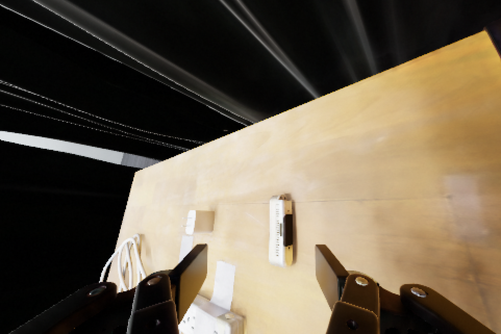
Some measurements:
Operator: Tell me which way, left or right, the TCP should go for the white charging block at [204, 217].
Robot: left
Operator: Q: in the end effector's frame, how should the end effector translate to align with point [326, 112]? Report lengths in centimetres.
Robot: right by 9cm / up by 14cm
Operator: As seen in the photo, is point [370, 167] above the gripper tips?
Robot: yes
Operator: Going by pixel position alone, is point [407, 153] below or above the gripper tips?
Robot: above
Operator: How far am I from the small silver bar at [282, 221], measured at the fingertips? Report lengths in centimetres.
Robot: 10cm
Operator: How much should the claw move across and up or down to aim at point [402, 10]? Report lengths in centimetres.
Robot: right by 14cm / up by 22cm
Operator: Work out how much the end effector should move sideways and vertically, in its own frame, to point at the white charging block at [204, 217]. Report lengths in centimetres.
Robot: left by 11cm / down by 3cm
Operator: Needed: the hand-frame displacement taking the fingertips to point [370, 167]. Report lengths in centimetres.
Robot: right by 12cm / up by 6cm / forward by 7cm
